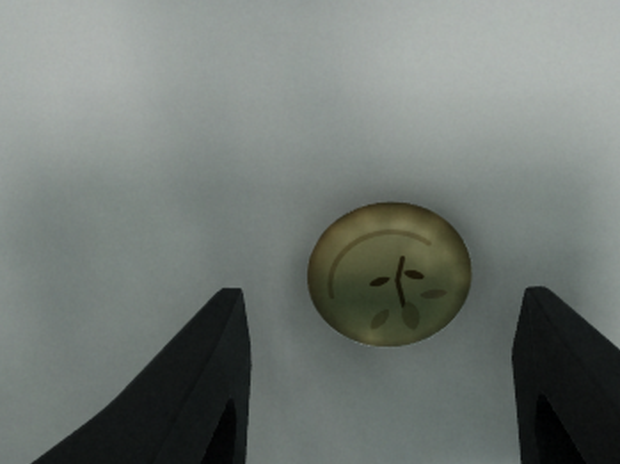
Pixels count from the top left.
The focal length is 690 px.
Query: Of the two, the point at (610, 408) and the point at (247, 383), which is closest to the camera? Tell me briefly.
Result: The point at (610, 408), by the look of it.
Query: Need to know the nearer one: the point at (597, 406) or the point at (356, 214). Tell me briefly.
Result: That's the point at (597, 406).
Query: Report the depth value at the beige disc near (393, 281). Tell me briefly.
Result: About 0.100 metres from the camera.
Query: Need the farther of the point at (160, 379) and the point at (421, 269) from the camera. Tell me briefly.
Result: That would be the point at (421, 269).
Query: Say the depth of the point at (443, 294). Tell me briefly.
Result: The point at (443, 294) sits about 0.101 metres away.
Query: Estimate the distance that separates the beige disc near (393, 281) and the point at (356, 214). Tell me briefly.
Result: Just about 0.012 metres.
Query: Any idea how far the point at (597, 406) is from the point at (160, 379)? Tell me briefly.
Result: I get 0.043 metres.
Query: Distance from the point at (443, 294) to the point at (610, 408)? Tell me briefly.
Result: ~0.044 metres
